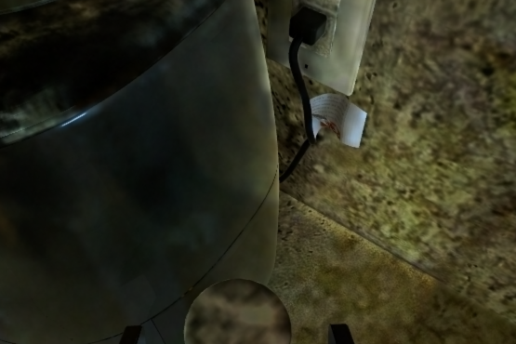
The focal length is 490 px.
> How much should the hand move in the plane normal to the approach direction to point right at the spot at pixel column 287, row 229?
4.9 cm to the right, 7.5 cm down
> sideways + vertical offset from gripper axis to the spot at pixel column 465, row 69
13.8 cm to the right, 9.3 cm up
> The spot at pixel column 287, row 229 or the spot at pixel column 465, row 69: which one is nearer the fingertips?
the spot at pixel column 465, row 69
